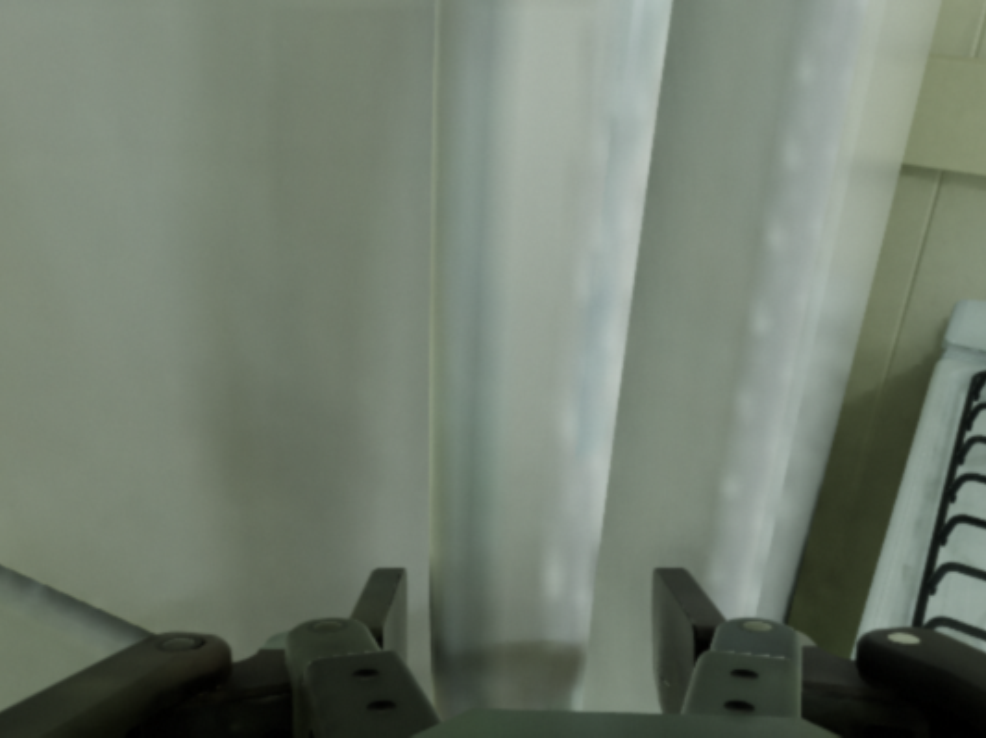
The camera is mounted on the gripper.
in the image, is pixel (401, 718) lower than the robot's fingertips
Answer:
yes
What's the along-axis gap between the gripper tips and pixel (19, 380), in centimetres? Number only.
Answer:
8.8
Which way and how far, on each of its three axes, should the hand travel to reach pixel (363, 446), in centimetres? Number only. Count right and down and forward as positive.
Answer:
[-3.8, -2.9, +3.6]
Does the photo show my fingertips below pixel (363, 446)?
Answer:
yes
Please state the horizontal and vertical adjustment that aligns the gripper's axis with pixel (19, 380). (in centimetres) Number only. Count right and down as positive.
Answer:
[-14.5, -4.1]
